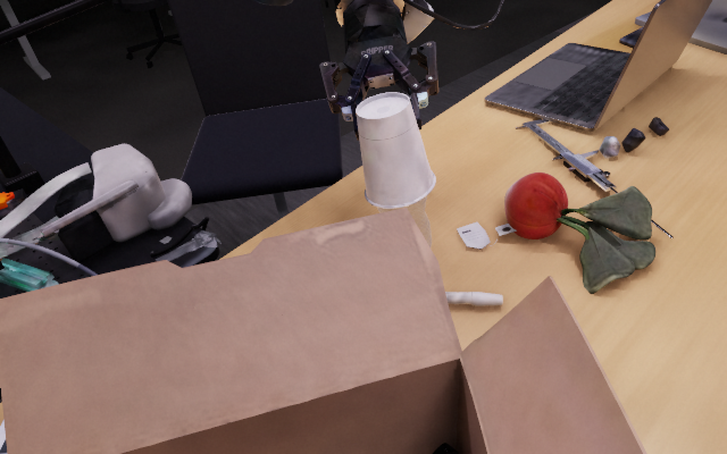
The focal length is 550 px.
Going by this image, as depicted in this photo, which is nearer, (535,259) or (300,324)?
(300,324)

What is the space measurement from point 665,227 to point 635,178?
112mm

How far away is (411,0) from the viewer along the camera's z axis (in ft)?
2.296

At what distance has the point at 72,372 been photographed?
282mm

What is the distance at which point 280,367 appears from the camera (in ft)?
0.977

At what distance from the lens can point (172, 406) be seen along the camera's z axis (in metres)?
0.287

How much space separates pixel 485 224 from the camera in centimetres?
75.7

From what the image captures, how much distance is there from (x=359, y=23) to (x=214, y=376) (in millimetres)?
485

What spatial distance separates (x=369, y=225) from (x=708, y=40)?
108.5 cm

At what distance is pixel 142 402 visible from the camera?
285mm

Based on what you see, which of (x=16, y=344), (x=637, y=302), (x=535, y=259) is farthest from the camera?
(x=535, y=259)

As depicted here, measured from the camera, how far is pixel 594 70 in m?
1.052

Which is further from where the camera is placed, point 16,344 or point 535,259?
point 535,259

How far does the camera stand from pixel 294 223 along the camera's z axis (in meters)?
0.815

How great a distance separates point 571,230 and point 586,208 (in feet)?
0.194

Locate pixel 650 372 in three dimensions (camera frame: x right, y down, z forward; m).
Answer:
(0.282, 0.143, 0.545)

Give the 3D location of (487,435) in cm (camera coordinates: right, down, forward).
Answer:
(6.0, 10.0, 26.7)
